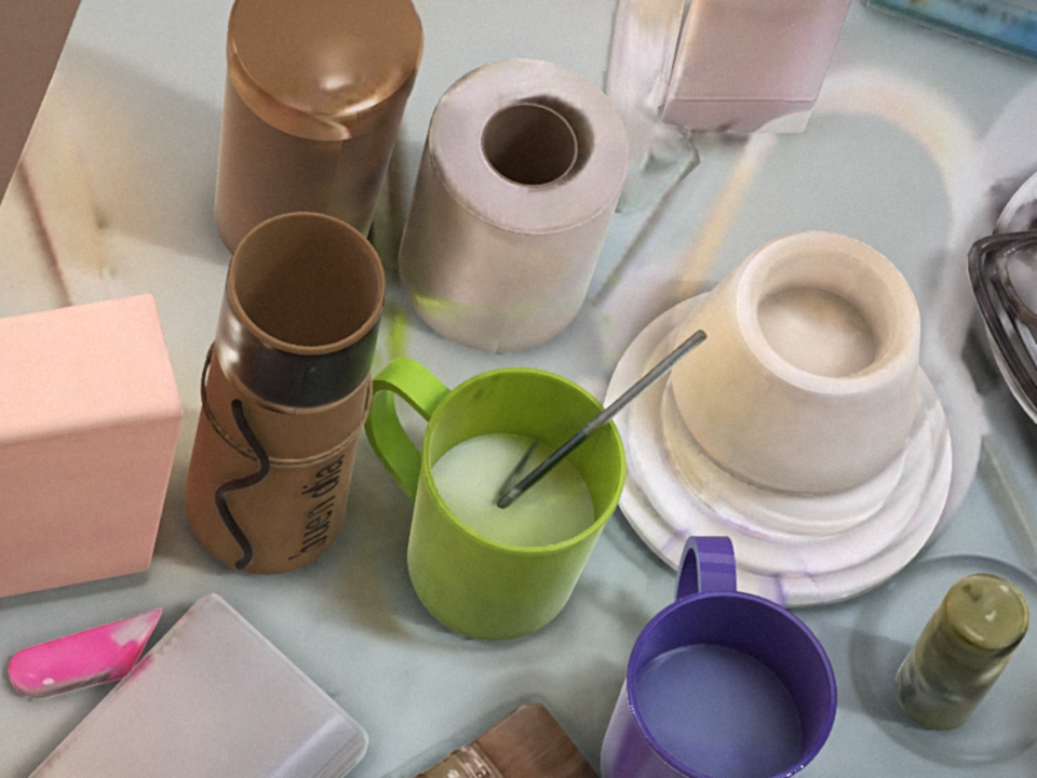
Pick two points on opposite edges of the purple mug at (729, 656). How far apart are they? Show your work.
Physical size: about 8.1 cm
Edges: (630, 656), (828, 656)
Apparent size = 828 - 630 = 198 px
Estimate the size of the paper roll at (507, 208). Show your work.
Physical size: about 13.6 cm
Edges: (462, 345), (556, 64)
Apparent size = sqrt((556 - 462)^2 + (345 - 64)^2) = 296 px
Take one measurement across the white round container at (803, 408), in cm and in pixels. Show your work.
Physical size: about 11.3 cm
Edges: (789, 492), (802, 231)
Apparent size = sqrt((802 - 789)^2 + (492 - 231)^2) = 261 px
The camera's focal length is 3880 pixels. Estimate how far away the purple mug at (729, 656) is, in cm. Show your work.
Distance = focal length * physical size / apparent size = 3880 * 8.1 / 198 = 158.7 cm
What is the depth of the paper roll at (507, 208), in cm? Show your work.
Distance = focal length * physical size / apparent size = 3880 * 13.6 / 296 = 178.3 cm
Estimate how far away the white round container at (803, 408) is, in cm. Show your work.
Distance = focal length * physical size / apparent size = 3880 * 11.3 / 261 = 168.0 cm
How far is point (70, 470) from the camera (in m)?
1.535
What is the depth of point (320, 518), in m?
1.621
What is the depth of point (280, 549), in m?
1.638
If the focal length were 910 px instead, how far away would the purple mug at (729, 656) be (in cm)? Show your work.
Distance = focal length * physical size / apparent size = 910 * 8.1 / 198 = 37.2 cm
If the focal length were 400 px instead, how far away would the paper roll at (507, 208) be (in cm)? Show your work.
Distance = focal length * physical size / apparent size = 400 * 13.6 / 296 = 18.4 cm
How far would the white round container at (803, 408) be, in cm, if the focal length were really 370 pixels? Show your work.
Distance = focal length * physical size / apparent size = 370 * 11.3 / 261 = 16.0 cm
